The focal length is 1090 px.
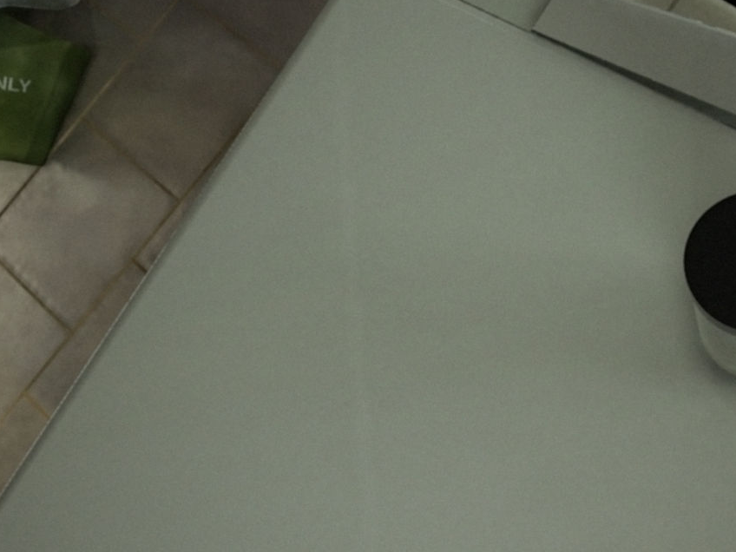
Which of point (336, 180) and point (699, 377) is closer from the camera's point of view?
point (699, 377)

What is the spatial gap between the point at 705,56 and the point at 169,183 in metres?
1.67

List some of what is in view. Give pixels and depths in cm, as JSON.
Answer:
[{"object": "green paper bag", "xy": [16, 74], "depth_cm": 201.2}]

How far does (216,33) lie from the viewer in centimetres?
208.3

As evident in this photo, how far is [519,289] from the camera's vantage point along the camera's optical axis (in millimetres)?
440

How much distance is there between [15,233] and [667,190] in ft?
6.11

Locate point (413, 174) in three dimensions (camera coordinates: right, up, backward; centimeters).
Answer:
(2.0, 4.4, -47.0)

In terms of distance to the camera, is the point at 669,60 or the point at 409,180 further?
the point at 409,180

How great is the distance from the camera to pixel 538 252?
1.448 feet

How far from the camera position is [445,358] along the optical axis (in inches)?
17.42

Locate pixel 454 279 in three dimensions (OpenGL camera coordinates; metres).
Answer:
(0.036, -0.002, -0.450)

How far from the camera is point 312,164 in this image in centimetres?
48.8

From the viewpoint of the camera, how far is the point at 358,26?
49.9 centimetres

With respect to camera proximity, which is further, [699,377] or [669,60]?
[669,60]

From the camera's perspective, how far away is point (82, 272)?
6.705ft

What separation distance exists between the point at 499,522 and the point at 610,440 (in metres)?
0.05

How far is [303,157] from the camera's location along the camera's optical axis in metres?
0.49

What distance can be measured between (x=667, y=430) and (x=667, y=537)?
1.54 inches
